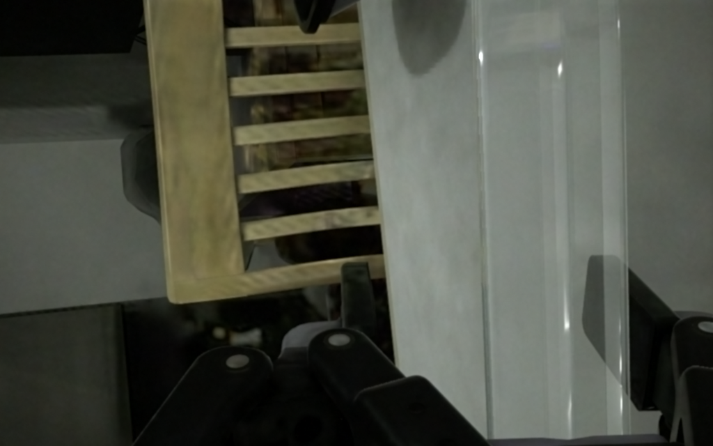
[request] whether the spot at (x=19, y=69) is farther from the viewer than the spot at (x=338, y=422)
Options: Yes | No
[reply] Yes
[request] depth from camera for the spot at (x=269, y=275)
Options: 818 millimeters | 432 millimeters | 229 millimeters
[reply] 818 millimeters
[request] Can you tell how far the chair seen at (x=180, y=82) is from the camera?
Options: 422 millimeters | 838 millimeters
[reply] 838 millimeters
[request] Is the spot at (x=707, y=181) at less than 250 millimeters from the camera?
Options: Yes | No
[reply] Yes
